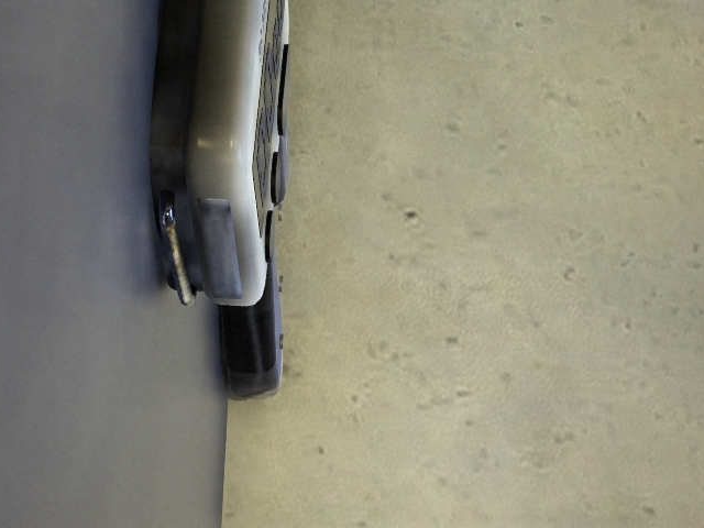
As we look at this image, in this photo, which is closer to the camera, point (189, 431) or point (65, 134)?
point (65, 134)

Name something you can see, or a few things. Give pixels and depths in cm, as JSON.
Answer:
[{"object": "kitchen timer", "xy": [229, 239], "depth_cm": 51.9}]

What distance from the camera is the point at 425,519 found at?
30.44 inches

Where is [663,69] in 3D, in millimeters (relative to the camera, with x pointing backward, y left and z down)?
(-848, -103, -64)

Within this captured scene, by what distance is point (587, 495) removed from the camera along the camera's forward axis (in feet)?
2.55

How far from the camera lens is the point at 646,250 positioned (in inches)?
32.14

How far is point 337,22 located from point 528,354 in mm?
137

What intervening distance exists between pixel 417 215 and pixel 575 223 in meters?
0.05

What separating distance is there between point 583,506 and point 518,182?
0.373 ft

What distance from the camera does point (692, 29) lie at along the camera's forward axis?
856 millimetres

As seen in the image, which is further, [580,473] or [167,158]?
[580,473]

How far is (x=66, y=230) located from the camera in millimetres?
378

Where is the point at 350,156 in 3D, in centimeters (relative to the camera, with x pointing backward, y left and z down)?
(-83.3, 0.1, -3.5)

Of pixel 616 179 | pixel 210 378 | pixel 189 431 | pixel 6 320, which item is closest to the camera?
pixel 6 320

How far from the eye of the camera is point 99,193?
1.370 feet

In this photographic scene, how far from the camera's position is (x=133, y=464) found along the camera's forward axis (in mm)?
487

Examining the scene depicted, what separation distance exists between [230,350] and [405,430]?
0.07m

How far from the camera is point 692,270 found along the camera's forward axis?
813 millimetres
